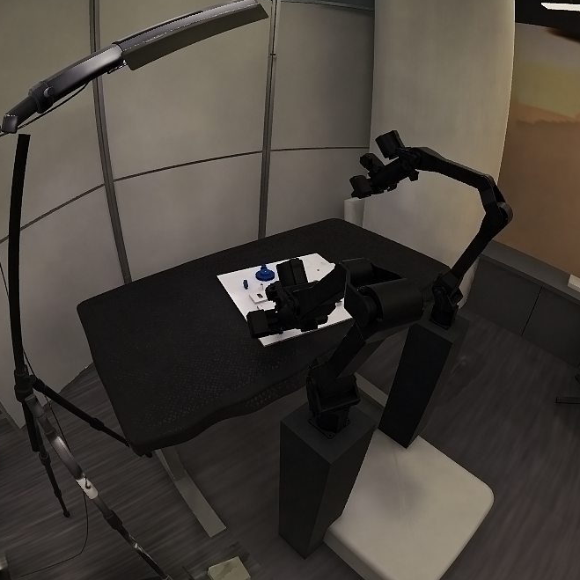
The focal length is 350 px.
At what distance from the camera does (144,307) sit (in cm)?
98.8

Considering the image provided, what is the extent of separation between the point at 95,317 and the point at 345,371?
2.555 feet

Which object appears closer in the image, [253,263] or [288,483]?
[288,483]

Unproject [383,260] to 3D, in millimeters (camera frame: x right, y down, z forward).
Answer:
(345, -108, 1268)

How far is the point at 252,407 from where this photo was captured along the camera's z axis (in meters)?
0.74

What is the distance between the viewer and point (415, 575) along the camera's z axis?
749mm

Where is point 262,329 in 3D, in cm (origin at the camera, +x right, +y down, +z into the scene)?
(-6.0, 8.8, 77.2)

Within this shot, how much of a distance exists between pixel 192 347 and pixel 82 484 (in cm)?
43.4

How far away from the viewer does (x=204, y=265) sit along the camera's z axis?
121.4 centimetres

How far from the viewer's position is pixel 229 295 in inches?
41.21

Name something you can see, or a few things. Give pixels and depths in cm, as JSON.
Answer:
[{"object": "beige rectangular block", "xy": [227, 579], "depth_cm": 88.1}, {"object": "light stand", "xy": [245, 10], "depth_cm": 59.2}]

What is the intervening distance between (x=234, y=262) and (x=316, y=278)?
312mm

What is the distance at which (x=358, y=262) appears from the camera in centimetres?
46.8

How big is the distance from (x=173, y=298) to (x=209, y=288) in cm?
11.8

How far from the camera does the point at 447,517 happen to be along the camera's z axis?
904mm

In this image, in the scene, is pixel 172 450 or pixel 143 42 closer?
pixel 143 42

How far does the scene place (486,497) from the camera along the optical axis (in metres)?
0.95

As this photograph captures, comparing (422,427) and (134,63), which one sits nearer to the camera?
(134,63)
